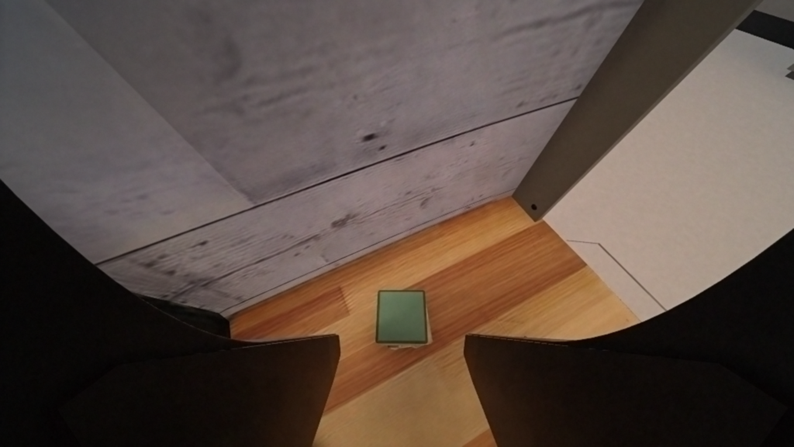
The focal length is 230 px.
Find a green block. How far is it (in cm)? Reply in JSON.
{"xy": [396, 328], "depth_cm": 13.0}
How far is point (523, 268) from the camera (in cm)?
23.2
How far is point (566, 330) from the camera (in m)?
0.203
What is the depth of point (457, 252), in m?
0.242
